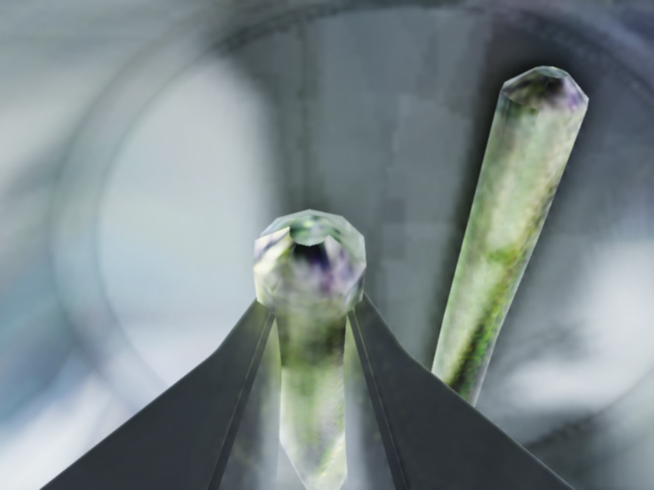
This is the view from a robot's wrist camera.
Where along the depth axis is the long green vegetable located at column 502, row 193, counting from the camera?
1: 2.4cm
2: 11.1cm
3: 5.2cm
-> 2
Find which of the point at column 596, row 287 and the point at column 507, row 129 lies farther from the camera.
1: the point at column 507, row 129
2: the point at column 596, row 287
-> 2
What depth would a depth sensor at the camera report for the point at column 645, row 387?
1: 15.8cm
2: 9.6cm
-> 1
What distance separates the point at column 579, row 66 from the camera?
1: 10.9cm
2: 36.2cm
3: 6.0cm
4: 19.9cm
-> 1
